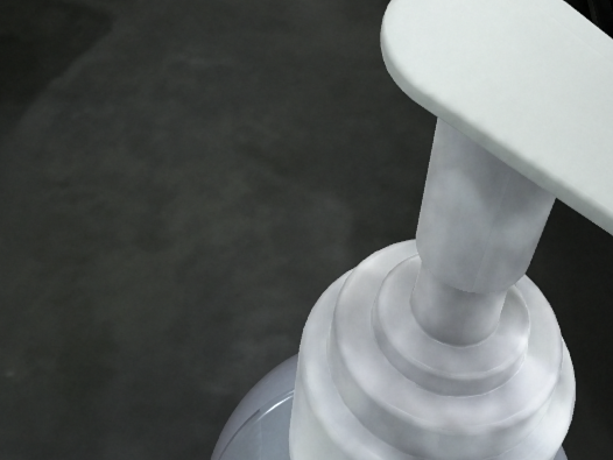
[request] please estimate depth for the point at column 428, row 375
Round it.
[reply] 8 cm
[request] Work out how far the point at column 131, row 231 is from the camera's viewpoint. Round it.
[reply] 32 cm
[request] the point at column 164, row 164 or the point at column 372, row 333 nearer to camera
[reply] the point at column 372, row 333
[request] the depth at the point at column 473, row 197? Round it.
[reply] 7 cm
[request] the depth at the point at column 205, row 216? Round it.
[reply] 33 cm
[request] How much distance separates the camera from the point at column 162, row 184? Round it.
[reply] 34 cm
